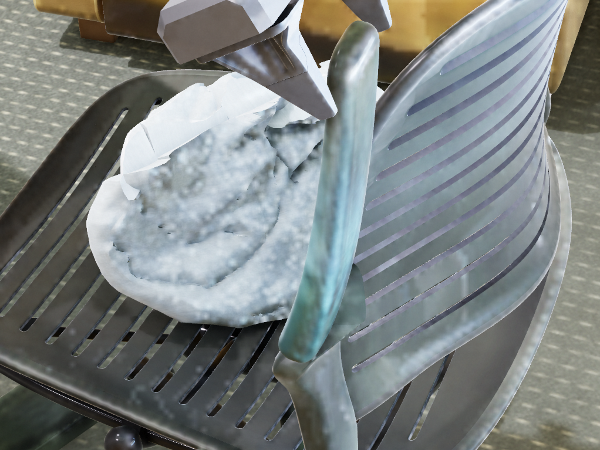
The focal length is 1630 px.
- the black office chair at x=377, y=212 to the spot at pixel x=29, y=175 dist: 4.0 ft.
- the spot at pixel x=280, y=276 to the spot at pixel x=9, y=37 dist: 4.0 ft.
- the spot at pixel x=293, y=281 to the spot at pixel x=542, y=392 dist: 2.1 ft.
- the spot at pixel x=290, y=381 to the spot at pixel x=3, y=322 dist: 1.3 ft.
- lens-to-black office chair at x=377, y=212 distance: 3.4 ft.
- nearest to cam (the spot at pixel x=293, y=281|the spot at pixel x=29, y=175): The spot at pixel x=293, y=281.
